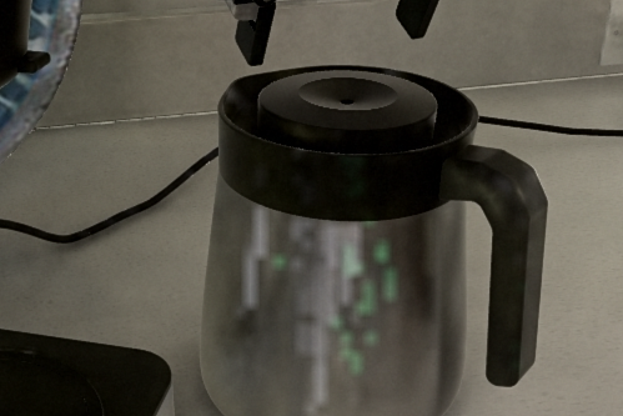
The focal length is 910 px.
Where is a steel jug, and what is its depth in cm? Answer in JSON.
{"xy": [381, 357], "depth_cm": 45.9}
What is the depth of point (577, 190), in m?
0.776
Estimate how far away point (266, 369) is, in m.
0.472
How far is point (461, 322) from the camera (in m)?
0.494
